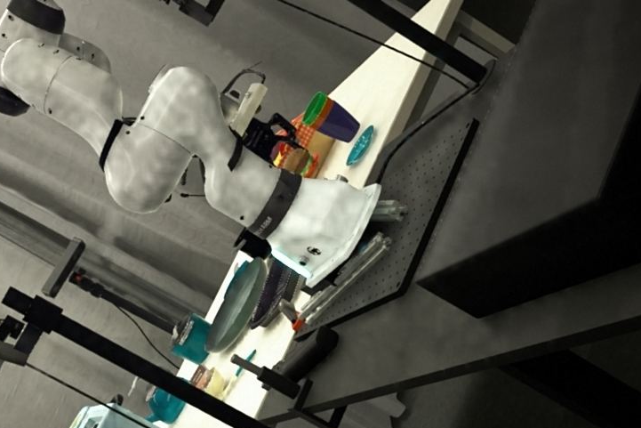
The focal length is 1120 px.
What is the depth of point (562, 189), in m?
1.018
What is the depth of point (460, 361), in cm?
128.2
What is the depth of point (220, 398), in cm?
232.7
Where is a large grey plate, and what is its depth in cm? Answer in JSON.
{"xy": [232, 310], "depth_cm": 266.4}
